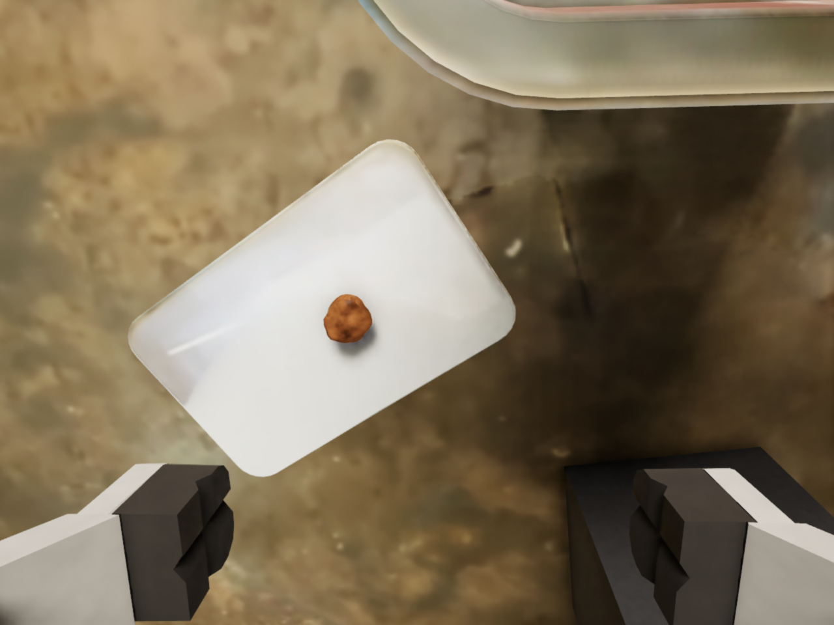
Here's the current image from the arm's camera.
the surface at (614, 495) or the surface at (260, 416) nearest fingertips: The surface at (260, 416).
gripper approach distance the surface at (469, 346): 0.19 m.
the surface at (469, 346) lateral displacement from the gripper axis: Right: 0.02 m.
